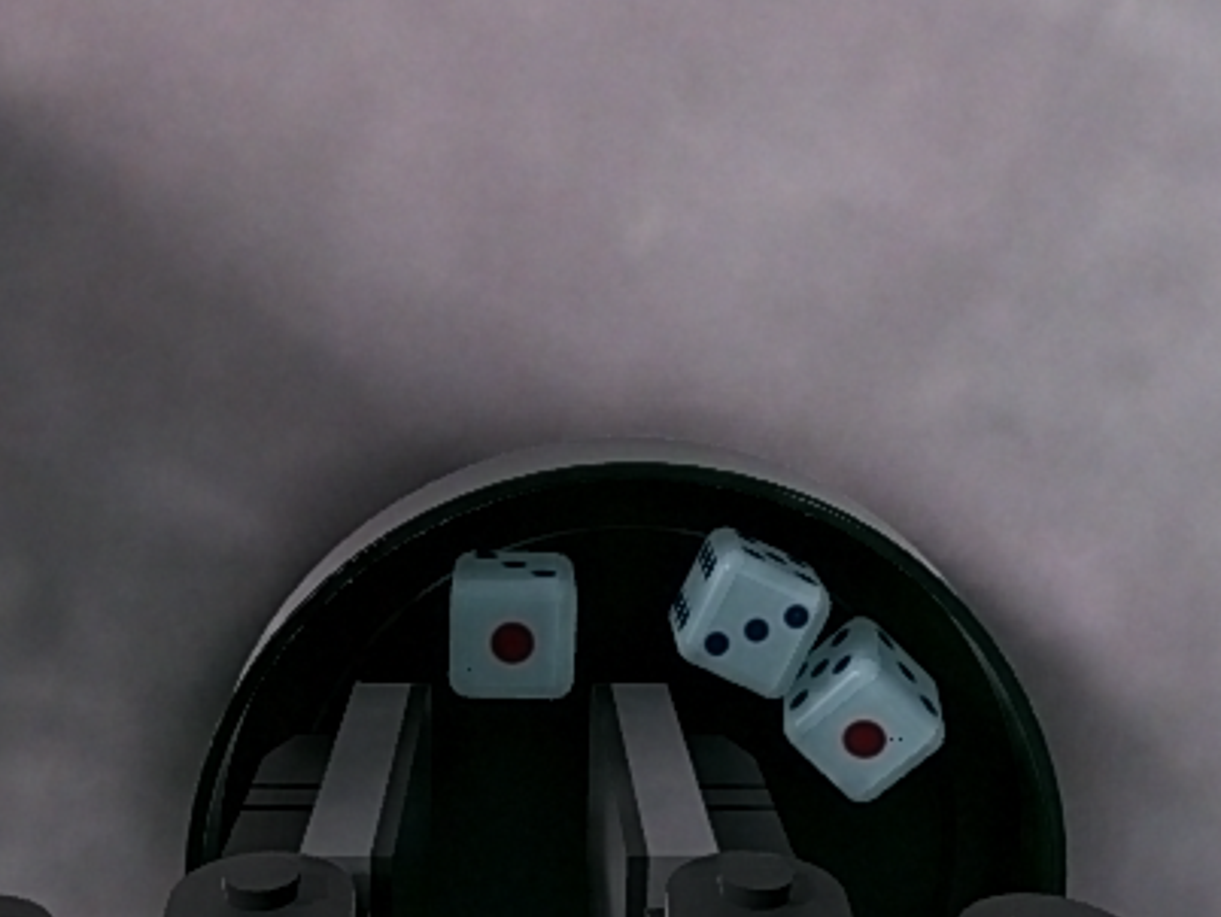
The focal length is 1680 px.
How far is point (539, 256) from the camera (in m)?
0.16
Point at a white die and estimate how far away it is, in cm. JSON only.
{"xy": [839, 709], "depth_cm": 15.3}
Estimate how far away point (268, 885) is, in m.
0.11
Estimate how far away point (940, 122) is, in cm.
16.0
